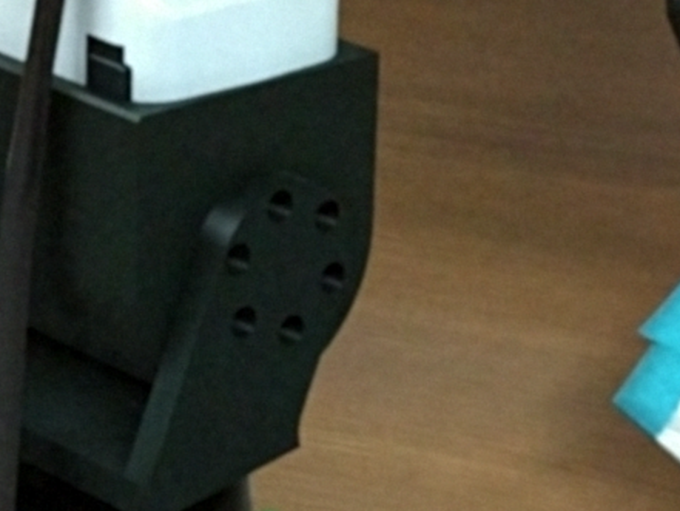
| the surface at (666,391) vs the surface at (403,30) nearer | the surface at (666,391) |
| the surface at (426,358) z distance from camera | 38.9 inches |
| distance from camera to the surface at (424,182) | 42.7 inches |
| the surface at (60,105) z-depth | 27.5 inches |
| distance camera to the surface at (45,170) | 27.8 inches |
| direct distance the surface at (60,105)–the surface at (403,30) | 19.3 inches |
